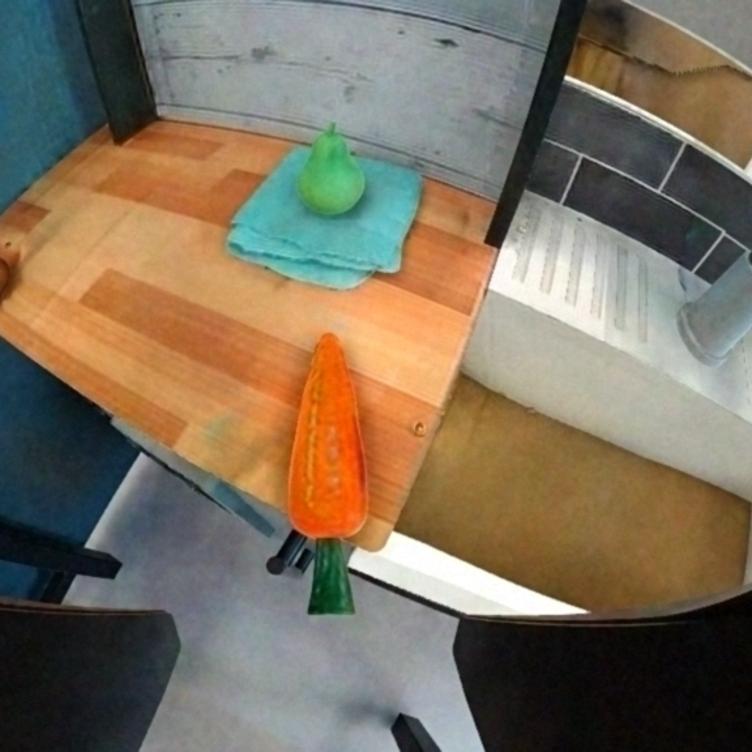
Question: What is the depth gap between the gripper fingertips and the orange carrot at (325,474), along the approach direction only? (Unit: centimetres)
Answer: Estimated 7.9 cm.

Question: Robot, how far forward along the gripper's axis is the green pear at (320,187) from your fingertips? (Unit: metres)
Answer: About 0.183 m.

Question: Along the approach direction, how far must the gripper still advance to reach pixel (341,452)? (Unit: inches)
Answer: Close to 3.4 in.

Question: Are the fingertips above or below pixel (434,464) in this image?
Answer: The fingertips appear below pixel (434,464) in the image.

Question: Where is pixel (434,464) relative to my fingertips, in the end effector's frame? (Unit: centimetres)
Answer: Measured from the fingertips in gripper coordinates, pixel (434,464) lies 7.3 cm to the right, 5.2 cm down and 20.0 cm forward.

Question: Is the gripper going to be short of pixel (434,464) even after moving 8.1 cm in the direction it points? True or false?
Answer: True

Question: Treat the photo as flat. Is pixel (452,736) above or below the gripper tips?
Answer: In the photo, pixel (452,736) is below the gripper tips.

